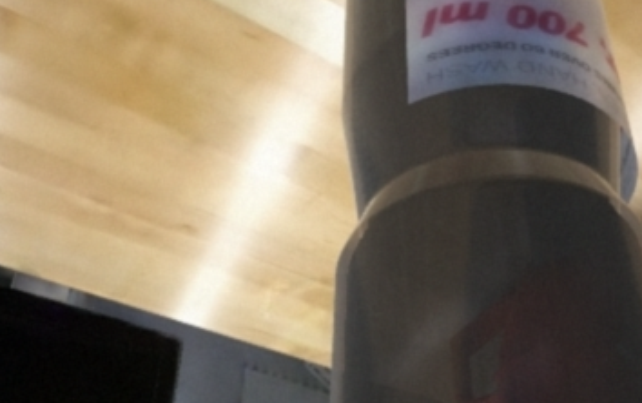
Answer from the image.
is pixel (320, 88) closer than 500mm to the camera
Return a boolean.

True

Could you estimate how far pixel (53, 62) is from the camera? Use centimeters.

35.5cm

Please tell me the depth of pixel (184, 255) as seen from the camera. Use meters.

0.468m

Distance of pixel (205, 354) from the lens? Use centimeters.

169.4cm

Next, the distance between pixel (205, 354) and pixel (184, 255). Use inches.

50.2in

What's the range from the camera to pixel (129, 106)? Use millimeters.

373mm

